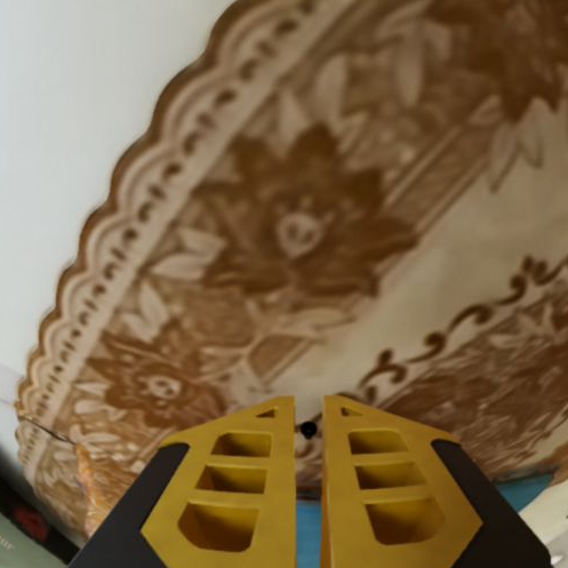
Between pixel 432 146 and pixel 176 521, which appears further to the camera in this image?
pixel 432 146

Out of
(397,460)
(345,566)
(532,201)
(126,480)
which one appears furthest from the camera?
(126,480)

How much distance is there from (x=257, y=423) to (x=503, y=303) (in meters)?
0.075

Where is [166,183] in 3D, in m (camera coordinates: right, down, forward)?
(-0.025, -0.021, 0.073)

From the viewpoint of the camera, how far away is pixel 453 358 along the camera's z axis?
0.102m

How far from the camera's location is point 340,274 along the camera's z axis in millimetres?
86

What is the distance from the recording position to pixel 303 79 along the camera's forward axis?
0.064m

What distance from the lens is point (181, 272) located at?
84 mm

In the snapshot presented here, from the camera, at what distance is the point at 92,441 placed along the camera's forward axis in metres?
0.117

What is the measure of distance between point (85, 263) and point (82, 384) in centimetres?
4.4

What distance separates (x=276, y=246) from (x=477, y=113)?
5.5 centimetres

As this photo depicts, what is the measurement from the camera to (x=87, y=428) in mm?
113

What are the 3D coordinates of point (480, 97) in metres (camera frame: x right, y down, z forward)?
(0.043, -0.041, 0.066)

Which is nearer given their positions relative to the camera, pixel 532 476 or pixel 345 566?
pixel 345 566

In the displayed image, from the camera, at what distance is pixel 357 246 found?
0.083 meters

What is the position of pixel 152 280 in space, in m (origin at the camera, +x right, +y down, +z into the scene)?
(-0.032, -0.001, 0.085)

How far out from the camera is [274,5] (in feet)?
0.185

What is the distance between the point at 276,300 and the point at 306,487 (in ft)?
0.299

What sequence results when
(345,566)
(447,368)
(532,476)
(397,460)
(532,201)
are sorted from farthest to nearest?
(532,476) → (447,368) → (532,201) → (397,460) → (345,566)

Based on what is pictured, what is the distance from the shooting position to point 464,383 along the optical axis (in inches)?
4.26

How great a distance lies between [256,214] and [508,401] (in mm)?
115

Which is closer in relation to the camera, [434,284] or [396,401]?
[434,284]

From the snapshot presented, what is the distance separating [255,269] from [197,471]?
0.152 ft
